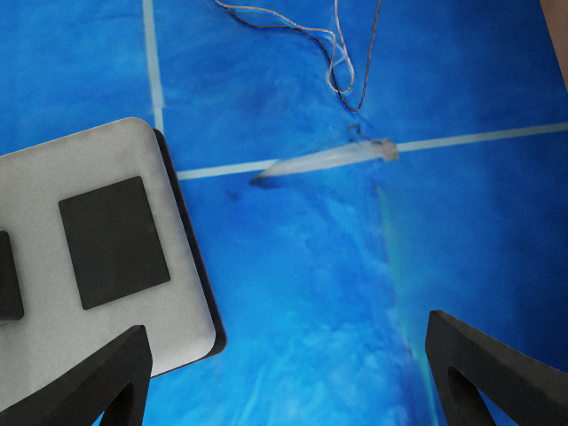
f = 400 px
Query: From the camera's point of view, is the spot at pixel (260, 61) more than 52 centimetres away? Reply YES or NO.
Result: YES.
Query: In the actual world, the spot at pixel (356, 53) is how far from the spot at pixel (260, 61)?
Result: Approx. 24.4 centimetres.
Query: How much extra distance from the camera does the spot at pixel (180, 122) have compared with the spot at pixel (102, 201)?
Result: Approx. 25.9 centimetres.
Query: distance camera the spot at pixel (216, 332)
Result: Approx. 75.3 centimetres.
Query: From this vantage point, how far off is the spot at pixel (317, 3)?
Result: Approx. 105.7 centimetres.
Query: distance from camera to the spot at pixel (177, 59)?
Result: Approx. 101.1 centimetres.
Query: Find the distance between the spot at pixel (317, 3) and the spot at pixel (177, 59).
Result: Approx. 39.3 centimetres.
